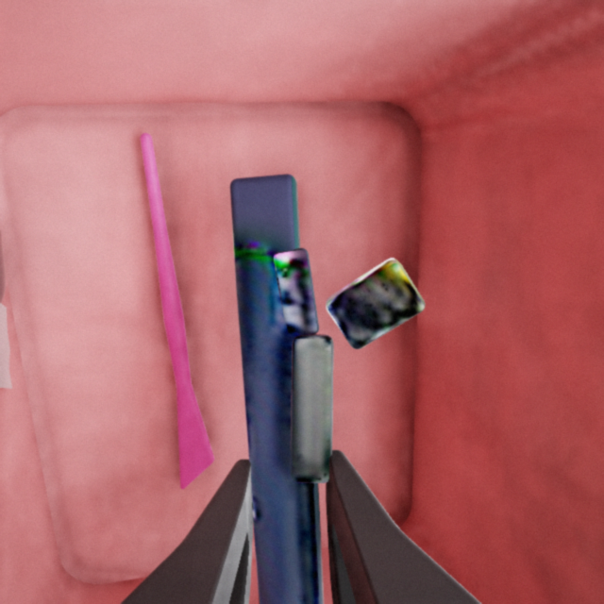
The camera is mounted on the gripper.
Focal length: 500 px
* **3D distance between the dark blue craft knife at (264,260) and the spot at (27,154):** 7.2 centimeters.
* **dist the spot at (595,430) to the spot at (447,323):** 5.0 centimeters.
* **the dark blue craft knife at (264,260) or the spot at (27,154) nearer camera:** The dark blue craft knife at (264,260).
